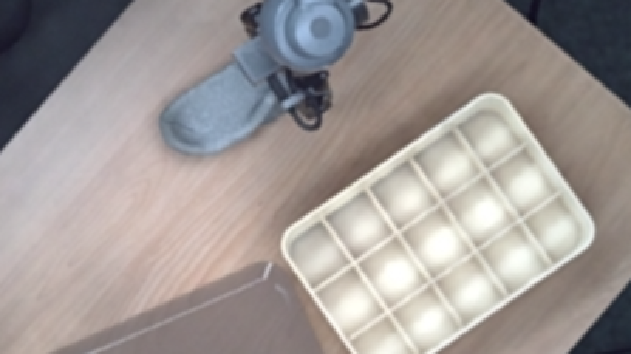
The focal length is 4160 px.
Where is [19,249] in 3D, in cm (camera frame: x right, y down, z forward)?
(-31.5, 7.7, 442.4)

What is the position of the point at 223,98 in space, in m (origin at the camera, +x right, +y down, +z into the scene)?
(-0.098, -0.084, 4.432)

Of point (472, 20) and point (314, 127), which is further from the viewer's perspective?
point (472, 20)

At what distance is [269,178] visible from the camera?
4437mm

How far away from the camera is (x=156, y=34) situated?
445.1cm

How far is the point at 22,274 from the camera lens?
442.1 cm

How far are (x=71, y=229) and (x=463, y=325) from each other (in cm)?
43.0

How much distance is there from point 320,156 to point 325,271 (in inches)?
4.84

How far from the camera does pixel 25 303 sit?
14.495 feet

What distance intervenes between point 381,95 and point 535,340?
31.0cm

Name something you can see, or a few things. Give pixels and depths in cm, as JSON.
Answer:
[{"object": "cream divided box", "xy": [430, 228], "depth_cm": 443.0}]

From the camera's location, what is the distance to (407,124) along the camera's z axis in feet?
14.585

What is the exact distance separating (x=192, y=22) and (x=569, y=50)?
78.1 cm

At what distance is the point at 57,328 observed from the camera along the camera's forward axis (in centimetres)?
441.6

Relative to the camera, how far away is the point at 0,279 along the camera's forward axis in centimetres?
442.0

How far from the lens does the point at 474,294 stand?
174.16 inches
